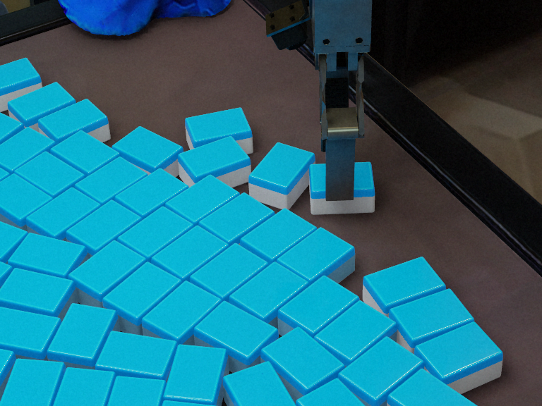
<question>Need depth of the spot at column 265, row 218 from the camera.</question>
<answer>Roughly 1034 mm from the viewpoint.</answer>
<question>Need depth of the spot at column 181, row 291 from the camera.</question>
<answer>Roughly 974 mm from the viewpoint.</answer>
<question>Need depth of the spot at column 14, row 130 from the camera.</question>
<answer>Roughly 1132 mm from the viewpoint.</answer>
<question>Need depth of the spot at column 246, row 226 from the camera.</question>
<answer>Roughly 1026 mm from the viewpoint.</answer>
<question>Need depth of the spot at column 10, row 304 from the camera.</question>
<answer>Roughly 973 mm from the viewpoint.</answer>
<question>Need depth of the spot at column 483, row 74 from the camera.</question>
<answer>Roughly 2356 mm from the viewpoint.</answer>
